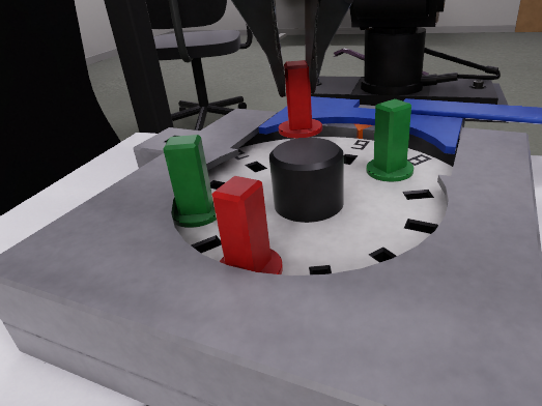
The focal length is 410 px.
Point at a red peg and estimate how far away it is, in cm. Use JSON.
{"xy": [300, 99], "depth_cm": 22.4}
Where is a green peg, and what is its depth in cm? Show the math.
Position in the image: (191, 185)
Edges: (182, 135), (195, 226)
Size in the image = sqrt((195 - 182)**2 + (226 - 135)**2) = 92 px
Real size ~ 4.1 cm
Distance = focal length * real size / size in the image = 410 * 4.1 / 92 = 18.3 cm
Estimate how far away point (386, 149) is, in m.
0.213
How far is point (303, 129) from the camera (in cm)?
23.2
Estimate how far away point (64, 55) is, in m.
1.203
